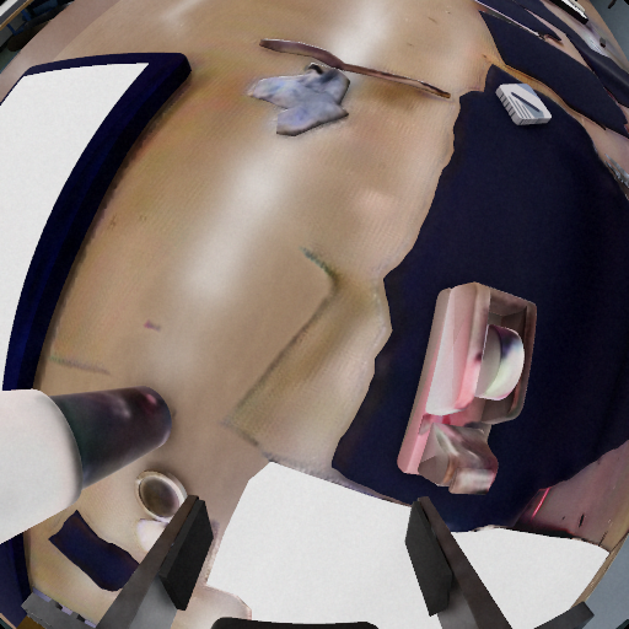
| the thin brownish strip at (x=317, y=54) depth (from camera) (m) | 0.26 |
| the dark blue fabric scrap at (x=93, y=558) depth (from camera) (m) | 0.20 |
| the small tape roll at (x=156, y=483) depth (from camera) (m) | 0.21 |
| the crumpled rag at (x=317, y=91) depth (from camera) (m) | 0.26 |
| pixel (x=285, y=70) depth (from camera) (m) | 0.27 |
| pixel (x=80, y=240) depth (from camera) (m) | 0.23 |
